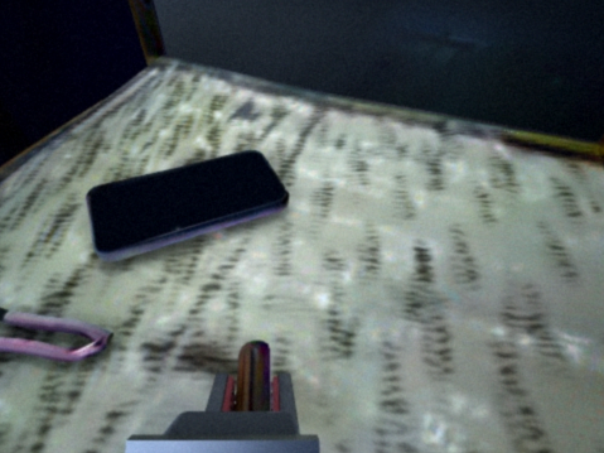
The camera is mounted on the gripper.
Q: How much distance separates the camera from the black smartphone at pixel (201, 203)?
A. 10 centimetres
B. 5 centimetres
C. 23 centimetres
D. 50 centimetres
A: C
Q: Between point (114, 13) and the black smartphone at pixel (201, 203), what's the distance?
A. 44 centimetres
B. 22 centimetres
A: A
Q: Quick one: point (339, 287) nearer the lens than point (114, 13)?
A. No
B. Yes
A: B
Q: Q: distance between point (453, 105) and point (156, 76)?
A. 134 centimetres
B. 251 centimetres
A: A
